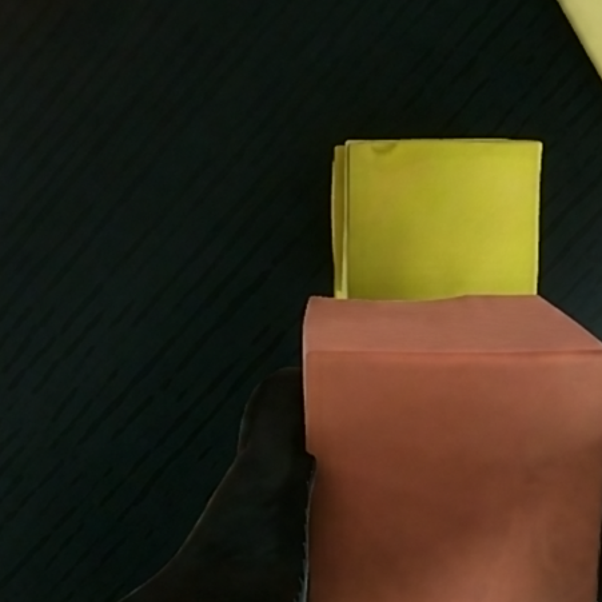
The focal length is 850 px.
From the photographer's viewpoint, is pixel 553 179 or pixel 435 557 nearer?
pixel 435 557

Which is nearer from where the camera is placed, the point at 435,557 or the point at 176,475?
the point at 435,557

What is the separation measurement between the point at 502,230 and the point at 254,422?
0.220 feet

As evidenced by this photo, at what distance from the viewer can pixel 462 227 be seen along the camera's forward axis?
147mm

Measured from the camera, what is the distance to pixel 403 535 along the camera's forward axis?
3.83 inches

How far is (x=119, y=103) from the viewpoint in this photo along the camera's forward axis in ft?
0.695

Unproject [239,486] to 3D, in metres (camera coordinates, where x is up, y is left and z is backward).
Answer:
(-0.019, 0.006, -0.088)

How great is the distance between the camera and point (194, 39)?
0.208m

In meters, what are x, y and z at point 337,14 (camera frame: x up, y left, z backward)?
(0.069, -0.009, -0.206)

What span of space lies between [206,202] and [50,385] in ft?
0.210

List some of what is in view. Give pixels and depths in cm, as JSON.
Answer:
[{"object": "salmon cube", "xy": [491, 486], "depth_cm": 9.6}]

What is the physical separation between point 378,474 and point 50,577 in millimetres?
172

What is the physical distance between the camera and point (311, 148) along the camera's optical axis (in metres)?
0.213

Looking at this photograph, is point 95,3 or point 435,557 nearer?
point 435,557

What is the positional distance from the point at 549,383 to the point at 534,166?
62 millimetres

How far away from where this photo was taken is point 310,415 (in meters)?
0.095

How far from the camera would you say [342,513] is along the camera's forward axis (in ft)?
0.317

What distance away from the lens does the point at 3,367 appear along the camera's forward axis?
226 mm
